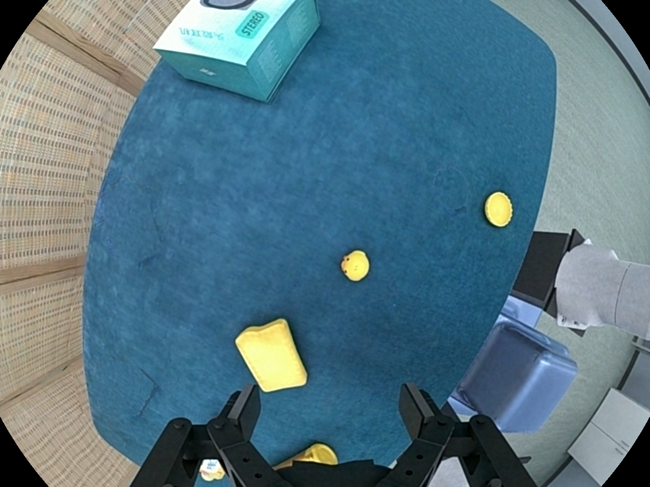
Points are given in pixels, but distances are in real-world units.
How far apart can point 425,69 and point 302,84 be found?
0.191 meters

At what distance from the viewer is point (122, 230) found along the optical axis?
0.324 metres

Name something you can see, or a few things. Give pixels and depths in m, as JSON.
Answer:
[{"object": "small round yellow toy", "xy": [354, 270], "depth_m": 0.297}, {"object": "yellow sponge", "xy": [282, 371], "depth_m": 0.312}]

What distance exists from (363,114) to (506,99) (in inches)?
10.43

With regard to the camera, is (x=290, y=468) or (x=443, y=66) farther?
(x=443, y=66)

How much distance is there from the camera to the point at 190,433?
0.078 meters

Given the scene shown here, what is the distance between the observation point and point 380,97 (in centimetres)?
30.8

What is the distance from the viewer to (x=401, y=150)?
315 mm

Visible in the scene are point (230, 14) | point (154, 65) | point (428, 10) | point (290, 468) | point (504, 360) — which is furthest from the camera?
point (154, 65)

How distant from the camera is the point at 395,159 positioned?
1.036ft

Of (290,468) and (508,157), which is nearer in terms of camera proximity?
(290,468)

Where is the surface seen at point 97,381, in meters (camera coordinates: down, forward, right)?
(0.317, 0.352, -0.521)

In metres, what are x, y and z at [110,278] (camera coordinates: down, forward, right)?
(0.062, 0.331, -0.377)

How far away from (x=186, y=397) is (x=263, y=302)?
257mm

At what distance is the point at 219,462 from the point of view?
3.14 inches

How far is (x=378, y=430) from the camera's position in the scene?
0.350m

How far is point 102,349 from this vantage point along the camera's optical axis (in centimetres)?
34.4

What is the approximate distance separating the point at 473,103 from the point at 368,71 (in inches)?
6.72
